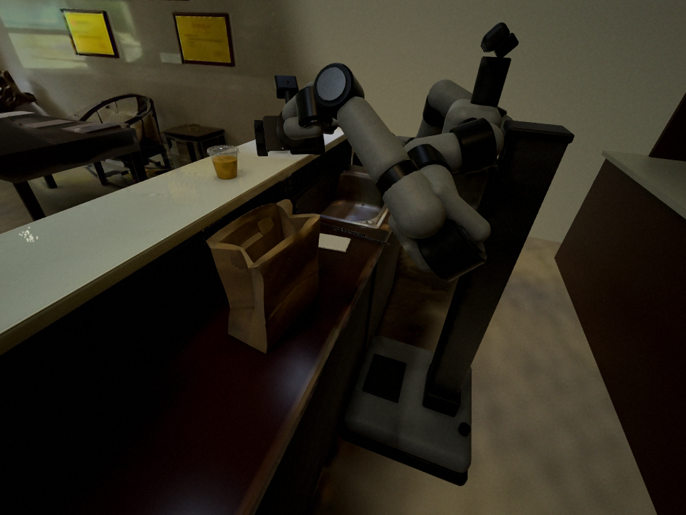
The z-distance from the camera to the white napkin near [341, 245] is 1061 millimeters.
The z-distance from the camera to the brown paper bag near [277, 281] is 612 millimeters.
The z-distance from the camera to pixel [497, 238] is 801 millimeters.
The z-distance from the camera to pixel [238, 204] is 823 millimeters.
